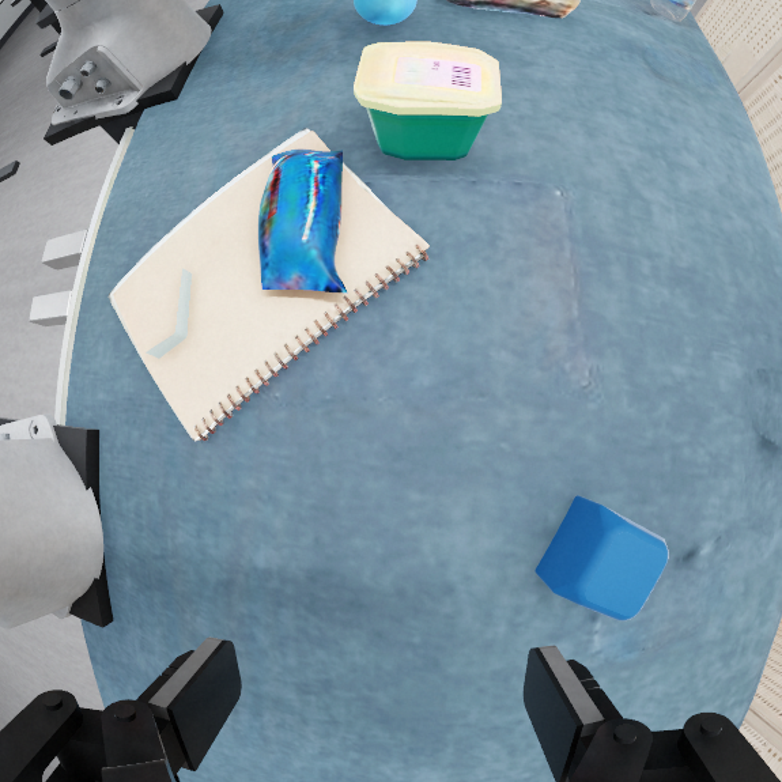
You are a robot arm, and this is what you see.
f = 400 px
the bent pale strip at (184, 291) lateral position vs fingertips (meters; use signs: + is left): 0.148
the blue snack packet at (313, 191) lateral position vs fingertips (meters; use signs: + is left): 0.052
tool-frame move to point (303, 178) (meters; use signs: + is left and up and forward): 0.060, 0.232, 0.123
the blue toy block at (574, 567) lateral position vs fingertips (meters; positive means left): -0.107
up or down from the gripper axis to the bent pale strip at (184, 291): up
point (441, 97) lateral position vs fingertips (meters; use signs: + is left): -0.029
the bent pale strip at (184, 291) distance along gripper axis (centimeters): 14.0
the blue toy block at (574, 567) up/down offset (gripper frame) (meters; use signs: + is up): -0.015
